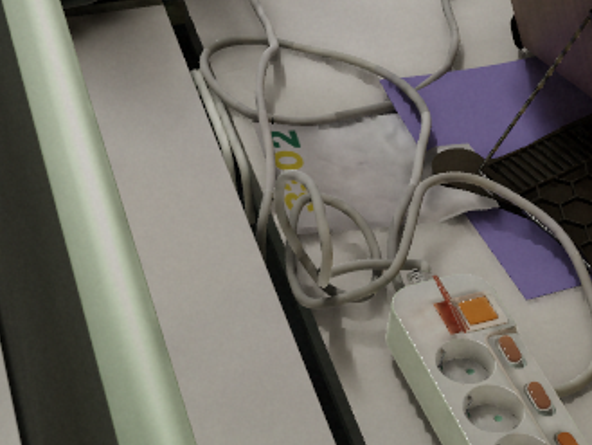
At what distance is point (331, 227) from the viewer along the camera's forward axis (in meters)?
1.20

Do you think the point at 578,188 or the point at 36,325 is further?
the point at 578,188

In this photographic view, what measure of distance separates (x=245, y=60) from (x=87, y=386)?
0.78 m

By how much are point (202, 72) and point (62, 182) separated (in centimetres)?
72.0

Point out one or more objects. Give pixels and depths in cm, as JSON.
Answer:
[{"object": "light grey cable", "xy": [337, 296], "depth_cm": 111.6}]

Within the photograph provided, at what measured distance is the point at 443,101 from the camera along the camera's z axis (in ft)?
4.32

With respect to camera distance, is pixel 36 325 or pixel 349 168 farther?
pixel 349 168

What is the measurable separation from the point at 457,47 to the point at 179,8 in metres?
0.25

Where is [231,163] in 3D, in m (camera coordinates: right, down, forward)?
(-0.051, -0.047, 1.279)

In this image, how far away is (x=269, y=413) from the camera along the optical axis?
1068 mm

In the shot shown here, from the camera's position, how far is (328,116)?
129.2 centimetres

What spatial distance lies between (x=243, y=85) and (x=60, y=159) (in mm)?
709

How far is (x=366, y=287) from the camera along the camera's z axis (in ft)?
3.63

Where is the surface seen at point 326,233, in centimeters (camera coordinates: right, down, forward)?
(2.0, 0.7, 105.6)

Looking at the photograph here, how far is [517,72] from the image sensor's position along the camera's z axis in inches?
53.32

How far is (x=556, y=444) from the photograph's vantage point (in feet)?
3.29

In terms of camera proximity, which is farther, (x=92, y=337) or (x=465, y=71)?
(x=465, y=71)

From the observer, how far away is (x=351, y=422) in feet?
3.54
